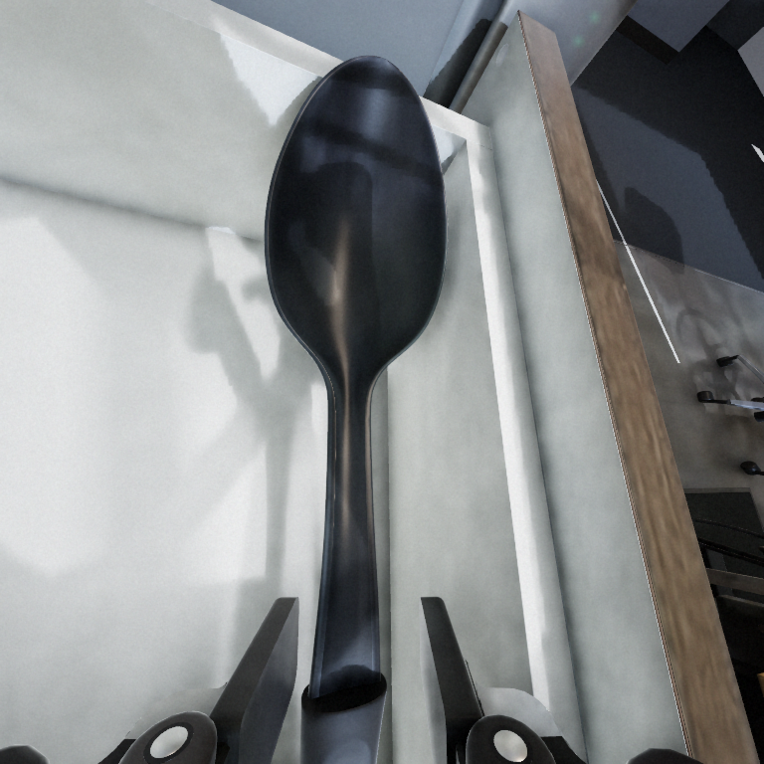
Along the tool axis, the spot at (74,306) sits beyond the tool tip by 3.3 cm.
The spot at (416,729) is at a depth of 11.3 cm.
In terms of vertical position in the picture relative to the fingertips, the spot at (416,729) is further down.
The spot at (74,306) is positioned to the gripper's left.
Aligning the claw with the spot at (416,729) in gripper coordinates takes 1.9 cm to the right and 5.2 cm down.
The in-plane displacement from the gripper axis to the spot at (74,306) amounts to 12.4 cm to the left and 10.6 cm up.
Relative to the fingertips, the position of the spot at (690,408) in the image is higher.
